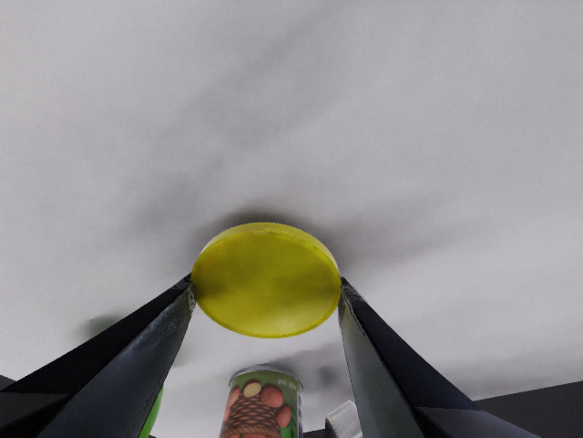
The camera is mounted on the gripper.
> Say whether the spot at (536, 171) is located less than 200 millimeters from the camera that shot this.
yes
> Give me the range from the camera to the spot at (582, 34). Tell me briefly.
Looks like 72 millimeters.
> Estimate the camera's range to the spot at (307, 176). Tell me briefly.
Estimated at 99 millimeters.
